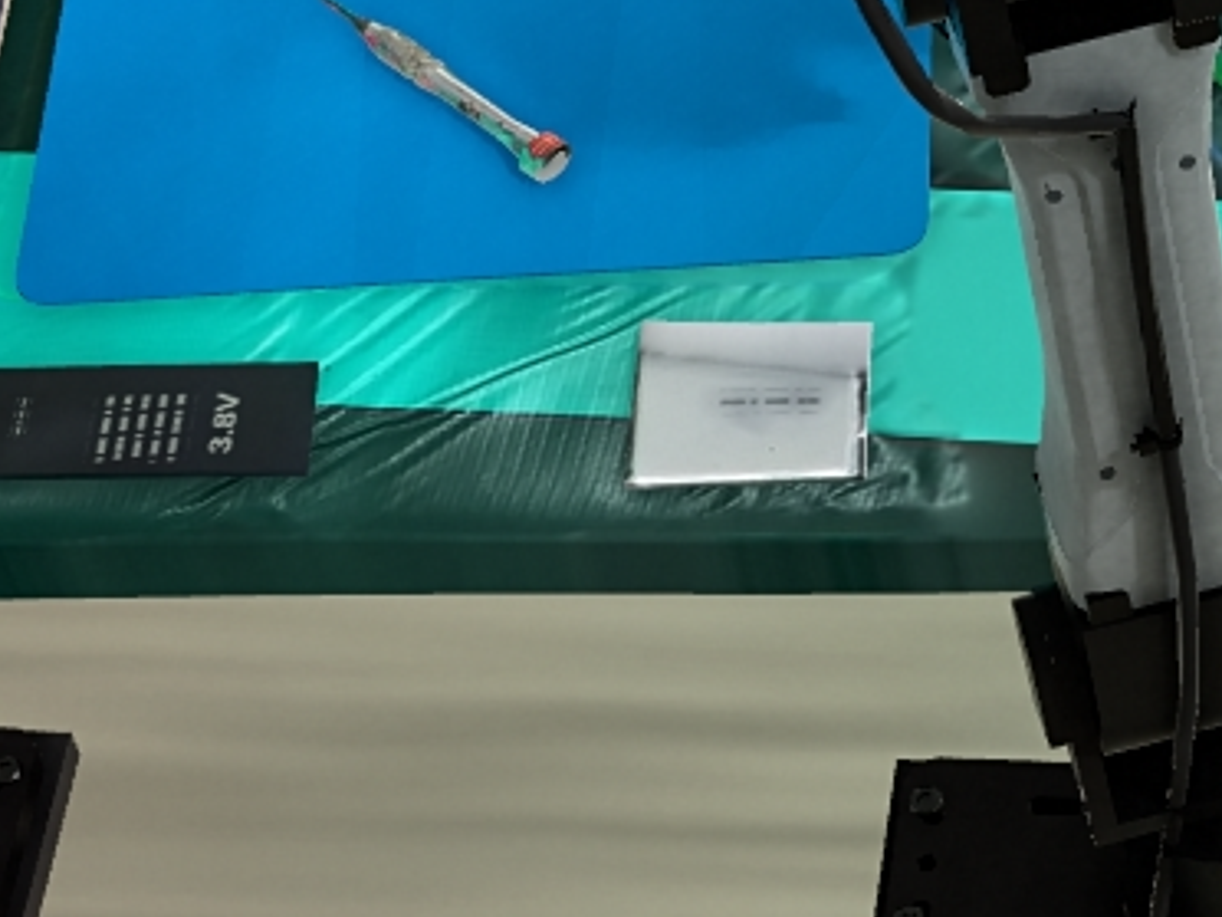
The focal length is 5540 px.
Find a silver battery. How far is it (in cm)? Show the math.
Location: (721, 425)
Endpoints: (630, 405), (866, 405)
Size in pixels = 866 − 630 = 236 px
True size ≈ 7.3 cm
Distance = focal length × true size / size in pixels = 5540 × 7.3 / 236 = 171.4 cm
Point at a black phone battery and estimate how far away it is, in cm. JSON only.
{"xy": [169, 402], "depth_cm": 172.7}
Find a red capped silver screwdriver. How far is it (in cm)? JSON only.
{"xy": [533, 152], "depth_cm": 176.4}
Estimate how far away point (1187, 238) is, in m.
1.372
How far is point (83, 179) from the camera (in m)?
1.791
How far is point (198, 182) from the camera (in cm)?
178.5
